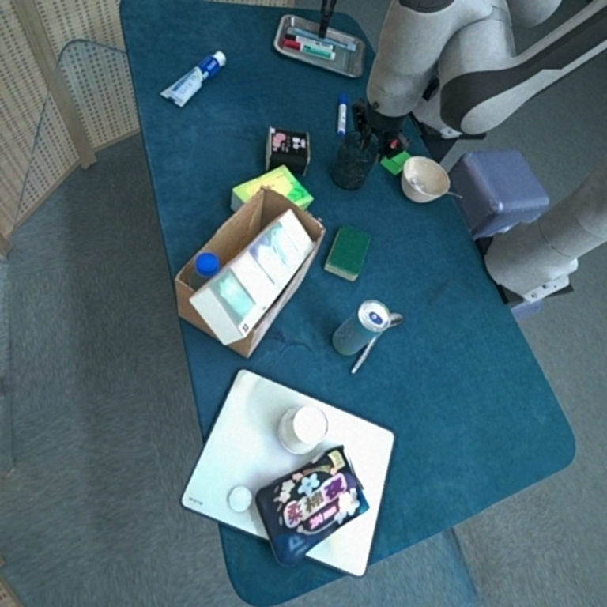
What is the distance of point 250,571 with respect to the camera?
0.516 meters

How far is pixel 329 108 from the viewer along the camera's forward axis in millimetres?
954

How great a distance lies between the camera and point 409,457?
63.4cm

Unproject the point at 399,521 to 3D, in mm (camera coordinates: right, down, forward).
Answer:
(155, 351, 588)

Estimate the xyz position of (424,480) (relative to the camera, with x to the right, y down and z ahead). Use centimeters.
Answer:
(20.7, 30.3, 62.4)

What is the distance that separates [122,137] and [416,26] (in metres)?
1.539

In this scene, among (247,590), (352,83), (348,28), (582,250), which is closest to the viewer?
(247,590)

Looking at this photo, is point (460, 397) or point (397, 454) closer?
point (397, 454)

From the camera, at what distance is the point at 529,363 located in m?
0.775

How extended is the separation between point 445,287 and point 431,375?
0.211 m

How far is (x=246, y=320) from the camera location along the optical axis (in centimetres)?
45.0

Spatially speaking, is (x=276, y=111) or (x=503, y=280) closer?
(x=503, y=280)

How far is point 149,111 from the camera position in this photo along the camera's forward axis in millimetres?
809

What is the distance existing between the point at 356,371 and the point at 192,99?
2.368ft

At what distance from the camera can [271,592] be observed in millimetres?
512

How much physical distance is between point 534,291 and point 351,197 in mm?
473

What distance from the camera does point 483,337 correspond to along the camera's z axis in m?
0.775
